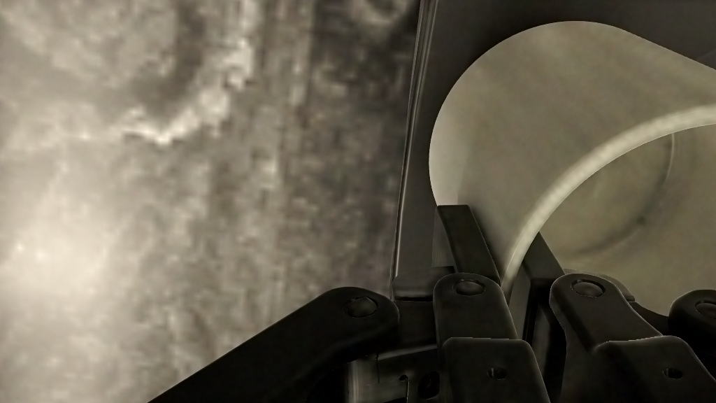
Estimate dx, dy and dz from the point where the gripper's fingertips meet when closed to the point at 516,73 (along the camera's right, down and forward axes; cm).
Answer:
(1.2, -4.1, 1.7)

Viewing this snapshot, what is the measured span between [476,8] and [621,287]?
0.425 feet

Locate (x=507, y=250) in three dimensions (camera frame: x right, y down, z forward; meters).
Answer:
(0.027, 0.009, 0.140)

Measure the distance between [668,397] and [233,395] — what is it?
0.053 metres

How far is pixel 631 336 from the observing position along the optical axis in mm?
113

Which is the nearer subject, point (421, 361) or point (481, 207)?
point (421, 361)

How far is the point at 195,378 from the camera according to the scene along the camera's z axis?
0.332ft

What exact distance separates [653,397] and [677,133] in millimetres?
150

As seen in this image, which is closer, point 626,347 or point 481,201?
point 626,347

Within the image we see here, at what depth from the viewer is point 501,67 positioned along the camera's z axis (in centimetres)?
20.0

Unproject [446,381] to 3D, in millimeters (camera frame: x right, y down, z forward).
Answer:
(11, 23, 100)

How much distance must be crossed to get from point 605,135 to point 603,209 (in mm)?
105

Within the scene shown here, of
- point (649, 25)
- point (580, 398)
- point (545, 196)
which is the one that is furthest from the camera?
point (649, 25)

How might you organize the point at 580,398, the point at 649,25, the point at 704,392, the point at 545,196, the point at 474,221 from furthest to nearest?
1. the point at 649,25
2. the point at 474,221
3. the point at 545,196
4. the point at 580,398
5. the point at 704,392

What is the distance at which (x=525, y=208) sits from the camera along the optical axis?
0.456 feet

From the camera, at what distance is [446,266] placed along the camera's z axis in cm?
14.5

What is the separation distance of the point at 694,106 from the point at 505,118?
4.8 centimetres

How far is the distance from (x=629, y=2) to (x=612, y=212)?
0.067 m

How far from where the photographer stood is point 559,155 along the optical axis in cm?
14.0

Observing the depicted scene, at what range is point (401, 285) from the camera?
0.139m

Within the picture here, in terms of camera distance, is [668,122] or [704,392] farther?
[668,122]

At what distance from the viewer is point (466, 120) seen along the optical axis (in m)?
0.195

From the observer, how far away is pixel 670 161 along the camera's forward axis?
9.00 inches

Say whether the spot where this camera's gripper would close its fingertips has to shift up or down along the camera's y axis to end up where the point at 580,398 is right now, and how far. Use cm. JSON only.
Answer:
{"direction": "down", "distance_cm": 2.0}

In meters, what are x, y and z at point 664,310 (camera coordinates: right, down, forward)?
(0.082, 0.029, 0.207)

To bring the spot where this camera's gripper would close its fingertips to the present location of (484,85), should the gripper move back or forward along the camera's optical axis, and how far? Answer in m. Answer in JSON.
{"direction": "forward", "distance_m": 0.027}

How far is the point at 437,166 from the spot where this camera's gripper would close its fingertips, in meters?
0.045
